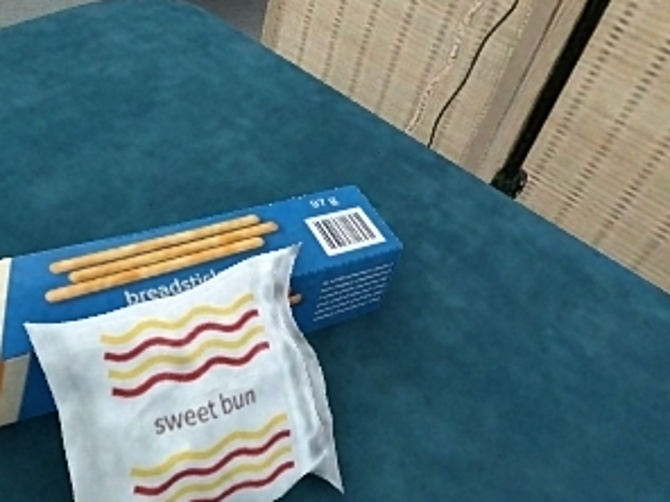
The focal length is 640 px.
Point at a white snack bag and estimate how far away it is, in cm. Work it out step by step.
Location: (243, 410)
Edges: (65, 449), (321, 373)
Size in the image = √((321 - 65)² + (449 - 373)²) = 267 px
Physical size ≈ 9.8 cm
Distance from the camera = focal length · physical size / size in the image = 640 · 9.8 / 267 = 23.5 cm
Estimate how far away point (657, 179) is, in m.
0.850
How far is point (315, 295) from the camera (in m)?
0.284
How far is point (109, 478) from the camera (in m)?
0.208
